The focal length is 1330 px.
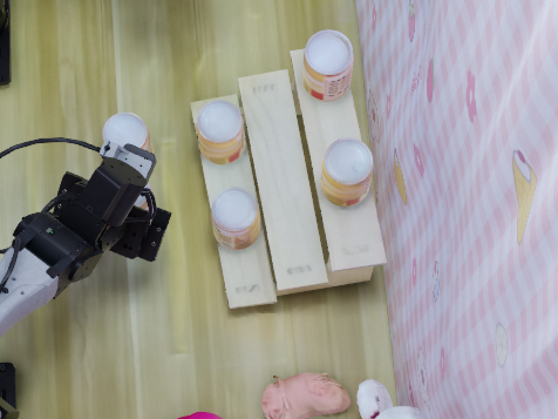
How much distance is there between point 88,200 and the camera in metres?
1.517

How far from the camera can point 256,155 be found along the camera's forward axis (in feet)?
5.869

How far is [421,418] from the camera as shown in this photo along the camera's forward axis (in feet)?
5.341

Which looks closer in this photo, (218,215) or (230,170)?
(218,215)

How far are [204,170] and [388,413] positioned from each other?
44.1 cm

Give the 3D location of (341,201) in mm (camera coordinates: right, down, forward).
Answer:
(79, -10, 1681)

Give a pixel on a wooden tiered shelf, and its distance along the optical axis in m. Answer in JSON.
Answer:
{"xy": [334, 122], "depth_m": 1.737}

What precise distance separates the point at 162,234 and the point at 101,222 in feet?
0.522

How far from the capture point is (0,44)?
1.924 m

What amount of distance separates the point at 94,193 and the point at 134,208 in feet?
0.432

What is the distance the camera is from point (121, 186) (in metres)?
1.505

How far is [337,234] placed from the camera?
1695mm

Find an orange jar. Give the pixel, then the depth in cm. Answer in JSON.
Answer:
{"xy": [229, 211], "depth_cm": 173.5}

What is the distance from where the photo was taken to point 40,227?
58.39 inches

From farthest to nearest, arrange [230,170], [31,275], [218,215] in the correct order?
[230,170] > [218,215] > [31,275]

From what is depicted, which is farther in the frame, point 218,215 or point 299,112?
point 299,112

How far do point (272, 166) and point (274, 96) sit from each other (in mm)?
99

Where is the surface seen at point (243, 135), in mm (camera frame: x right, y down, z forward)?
(-48, -99, 1797)

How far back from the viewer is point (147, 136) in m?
1.826
